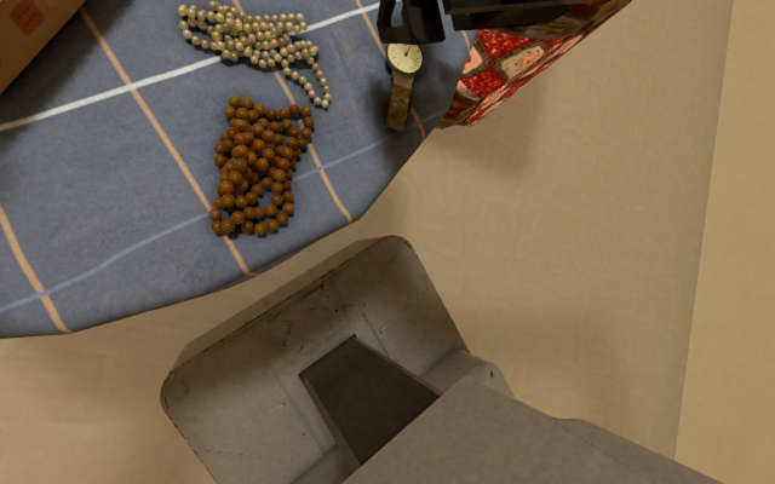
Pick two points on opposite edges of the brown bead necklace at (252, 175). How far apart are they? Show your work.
Real size ~ 8.7 cm
Edge pixels: (240, 223), (271, 109)
Apparent size = sqrt((271 - 240)**2 + (223 - 109)**2) = 118 px
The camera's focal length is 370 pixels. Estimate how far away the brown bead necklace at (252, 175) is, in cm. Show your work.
Distance = focal length * real size / apparent size = 370 * 8.7 / 118 = 27.3 cm
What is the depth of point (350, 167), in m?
0.299
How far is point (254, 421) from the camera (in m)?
0.619
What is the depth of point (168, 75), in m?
0.253
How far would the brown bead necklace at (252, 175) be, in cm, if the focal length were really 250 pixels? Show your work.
Distance = focal length * real size / apparent size = 250 * 8.7 / 118 = 18.4 cm
